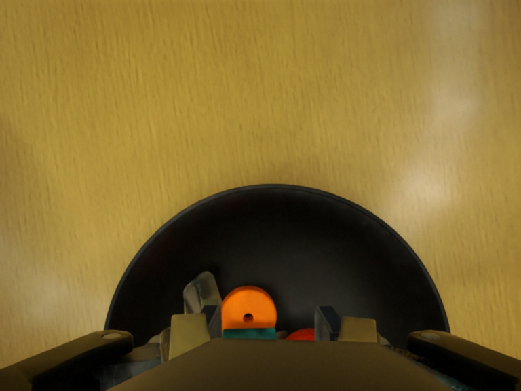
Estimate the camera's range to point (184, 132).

282 mm

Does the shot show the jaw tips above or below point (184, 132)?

below

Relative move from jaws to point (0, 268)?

168 mm left; 7 mm up; 108 mm forward

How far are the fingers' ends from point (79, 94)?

197 mm

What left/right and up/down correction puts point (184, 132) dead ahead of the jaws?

51 mm left; 93 mm up

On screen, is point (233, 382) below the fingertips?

yes

